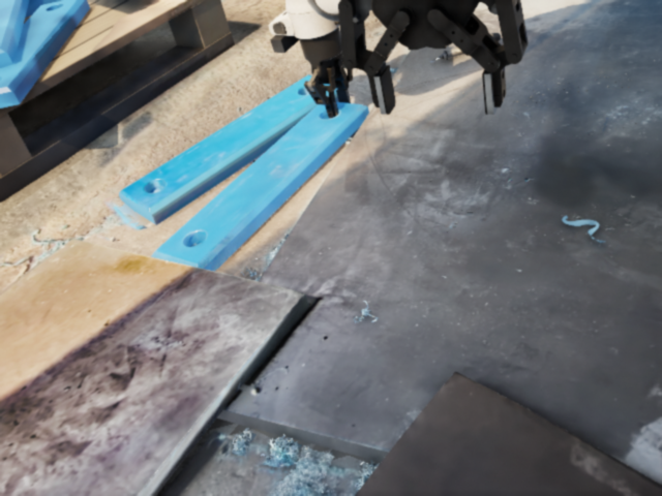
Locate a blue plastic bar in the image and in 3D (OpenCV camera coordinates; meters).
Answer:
(242, 218), at (-0.141, -0.047, 1.053)

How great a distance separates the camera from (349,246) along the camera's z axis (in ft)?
3.109

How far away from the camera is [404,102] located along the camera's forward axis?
125.5cm

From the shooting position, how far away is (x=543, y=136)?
1.061 m

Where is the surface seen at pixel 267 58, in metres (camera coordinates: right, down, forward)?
(-0.146, -0.434, 1.515)

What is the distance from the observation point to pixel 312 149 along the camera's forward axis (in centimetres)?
117.4

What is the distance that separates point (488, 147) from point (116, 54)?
1.026m

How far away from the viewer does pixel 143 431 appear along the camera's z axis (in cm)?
74.0

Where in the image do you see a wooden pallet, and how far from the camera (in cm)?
(199, 40), 147.5 cm

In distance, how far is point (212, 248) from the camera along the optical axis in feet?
3.310

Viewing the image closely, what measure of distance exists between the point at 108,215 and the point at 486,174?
26.20 inches

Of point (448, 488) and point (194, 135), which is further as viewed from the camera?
point (194, 135)

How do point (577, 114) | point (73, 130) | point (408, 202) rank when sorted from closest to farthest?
point (408, 202)
point (577, 114)
point (73, 130)

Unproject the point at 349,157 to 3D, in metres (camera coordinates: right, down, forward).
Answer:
(0.031, -0.156, 1.141)

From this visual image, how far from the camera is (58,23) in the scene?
1.355 m

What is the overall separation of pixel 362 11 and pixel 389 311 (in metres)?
0.402

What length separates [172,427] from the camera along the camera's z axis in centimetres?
73.3

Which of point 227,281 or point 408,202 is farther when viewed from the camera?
point 408,202

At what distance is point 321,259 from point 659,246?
43.6 cm
